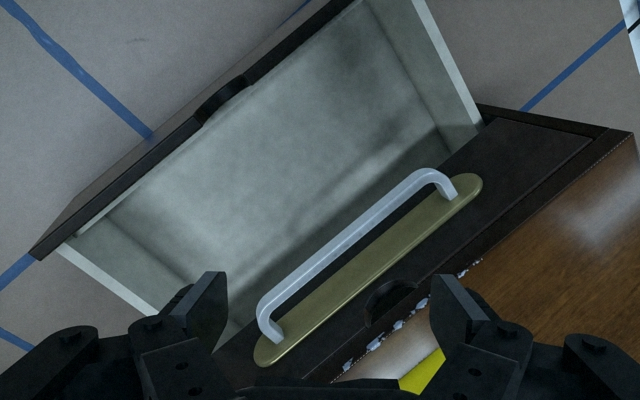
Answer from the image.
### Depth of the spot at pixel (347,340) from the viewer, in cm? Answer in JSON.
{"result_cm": 23.9}

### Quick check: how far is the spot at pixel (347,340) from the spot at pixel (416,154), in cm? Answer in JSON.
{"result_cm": 23.8}

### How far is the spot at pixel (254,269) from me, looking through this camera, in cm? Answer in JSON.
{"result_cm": 40.6}

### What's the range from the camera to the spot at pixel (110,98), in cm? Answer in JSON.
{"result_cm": 32.6}

